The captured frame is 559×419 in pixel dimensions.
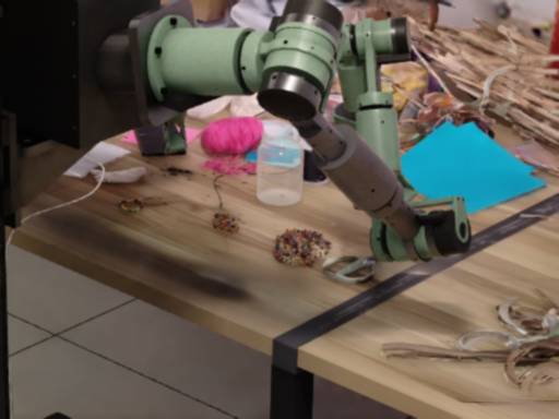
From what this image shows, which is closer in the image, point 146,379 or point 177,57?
point 177,57

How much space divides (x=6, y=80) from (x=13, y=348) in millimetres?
1770

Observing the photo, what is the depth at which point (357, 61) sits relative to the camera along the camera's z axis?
3378 mm

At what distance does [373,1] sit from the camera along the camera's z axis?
14.332 ft

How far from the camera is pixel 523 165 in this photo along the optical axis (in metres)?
3.990

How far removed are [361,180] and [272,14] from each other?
1367mm

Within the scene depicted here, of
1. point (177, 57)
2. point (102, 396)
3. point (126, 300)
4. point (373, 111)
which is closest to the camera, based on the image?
point (177, 57)

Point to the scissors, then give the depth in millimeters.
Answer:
(368, 263), 3613 millimeters

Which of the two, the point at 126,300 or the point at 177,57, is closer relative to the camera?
the point at 177,57

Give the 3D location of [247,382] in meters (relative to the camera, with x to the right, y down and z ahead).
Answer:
(-0.069, 0.371, 4.806)

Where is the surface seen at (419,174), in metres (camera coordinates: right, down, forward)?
(0.247, -0.062, 3.945)

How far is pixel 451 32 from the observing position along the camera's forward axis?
4338mm

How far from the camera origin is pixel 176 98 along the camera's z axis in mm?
3091

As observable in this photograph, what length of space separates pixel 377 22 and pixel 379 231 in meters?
0.316

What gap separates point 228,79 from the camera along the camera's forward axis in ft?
10.007

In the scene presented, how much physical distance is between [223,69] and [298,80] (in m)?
0.121

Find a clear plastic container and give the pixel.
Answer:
(272, 172)

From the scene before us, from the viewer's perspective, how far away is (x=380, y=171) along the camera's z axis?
10.292ft

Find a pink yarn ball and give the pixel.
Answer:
[229,129]

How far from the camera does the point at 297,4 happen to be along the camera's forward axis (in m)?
3.040
